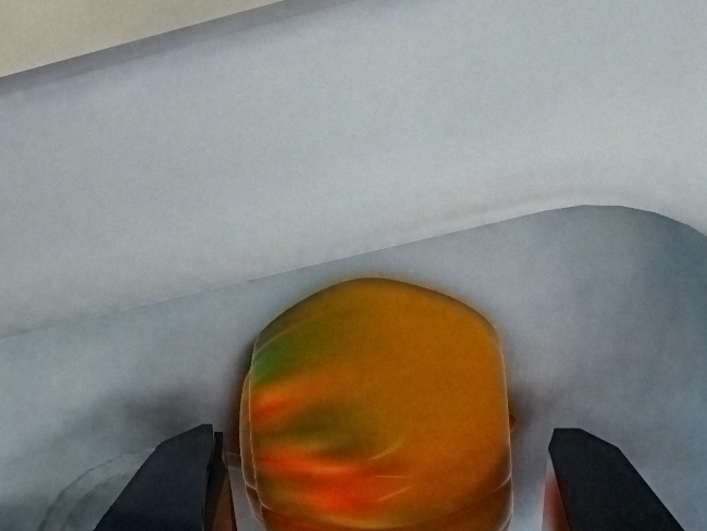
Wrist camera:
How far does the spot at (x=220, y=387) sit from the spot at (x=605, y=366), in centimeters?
The distance is about 6.9 centimeters.
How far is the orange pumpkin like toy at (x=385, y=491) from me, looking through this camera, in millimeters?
The orange pumpkin like toy at (x=385, y=491) sits about 168 millimeters away.
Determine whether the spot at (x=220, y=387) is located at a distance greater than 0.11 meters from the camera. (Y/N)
Y
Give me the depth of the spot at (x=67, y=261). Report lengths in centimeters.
I'd say 12.1 centimeters.
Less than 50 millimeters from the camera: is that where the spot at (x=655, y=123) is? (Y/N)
N
